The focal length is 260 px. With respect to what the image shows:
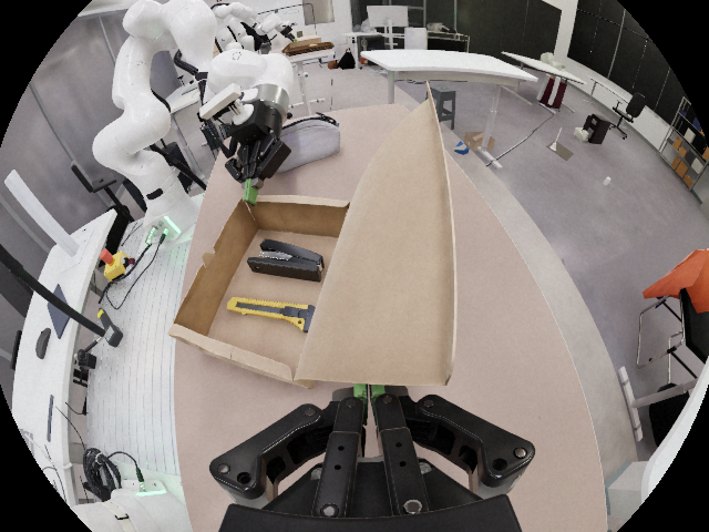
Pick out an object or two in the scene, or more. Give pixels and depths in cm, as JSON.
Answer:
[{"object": "brown cardboard box", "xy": [382, 229], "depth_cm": 17.0}, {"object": "yellow utility knife", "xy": [296, 317], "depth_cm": 33.8}, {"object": "black stapler", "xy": [287, 264], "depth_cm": 36.1}, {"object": "emergency stop button", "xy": [115, 264], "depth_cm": 55.1}, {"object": "rectangular post", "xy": [76, 246], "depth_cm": 54.8}]

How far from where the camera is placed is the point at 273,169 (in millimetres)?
368

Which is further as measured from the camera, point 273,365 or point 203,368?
point 203,368

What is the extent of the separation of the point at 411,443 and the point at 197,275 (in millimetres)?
333

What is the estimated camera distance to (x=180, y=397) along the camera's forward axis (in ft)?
0.939

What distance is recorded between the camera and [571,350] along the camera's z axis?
1031 mm

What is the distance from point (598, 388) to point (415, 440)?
1682 mm

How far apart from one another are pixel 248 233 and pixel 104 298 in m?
0.660

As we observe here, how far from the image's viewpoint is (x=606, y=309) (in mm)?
1112

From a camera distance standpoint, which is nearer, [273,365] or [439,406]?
[439,406]

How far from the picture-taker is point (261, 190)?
0.516 m

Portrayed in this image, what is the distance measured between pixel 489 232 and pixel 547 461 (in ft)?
1.254

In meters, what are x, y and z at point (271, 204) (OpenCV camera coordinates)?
(-0.131, -0.098, 0.387)

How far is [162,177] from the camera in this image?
0.523 metres

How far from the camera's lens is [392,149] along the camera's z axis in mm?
219

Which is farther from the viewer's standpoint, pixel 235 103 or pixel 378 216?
pixel 235 103

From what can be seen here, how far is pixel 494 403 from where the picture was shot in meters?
0.262

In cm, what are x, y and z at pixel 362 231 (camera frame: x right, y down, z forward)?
(0.6, -2.6, 19.3)
